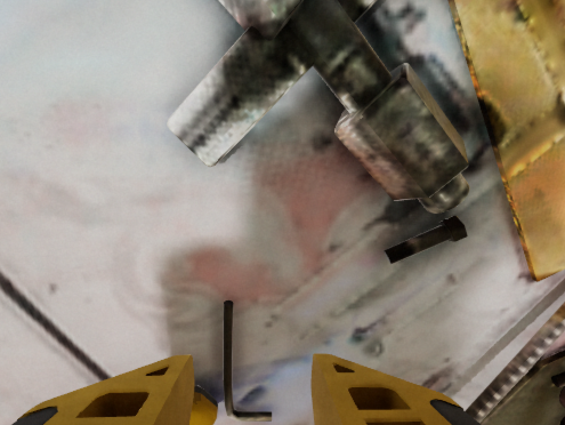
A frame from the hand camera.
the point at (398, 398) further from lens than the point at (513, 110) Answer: No
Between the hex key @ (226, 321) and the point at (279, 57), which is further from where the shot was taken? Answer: The hex key @ (226, 321)
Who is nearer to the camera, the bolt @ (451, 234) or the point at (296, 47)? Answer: The point at (296, 47)
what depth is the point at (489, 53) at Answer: 10 centimetres
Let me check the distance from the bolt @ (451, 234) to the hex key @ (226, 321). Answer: 9 centimetres
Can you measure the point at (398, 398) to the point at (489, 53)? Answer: 10 centimetres
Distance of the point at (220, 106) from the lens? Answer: 8 centimetres
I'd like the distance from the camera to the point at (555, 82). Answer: 10 centimetres
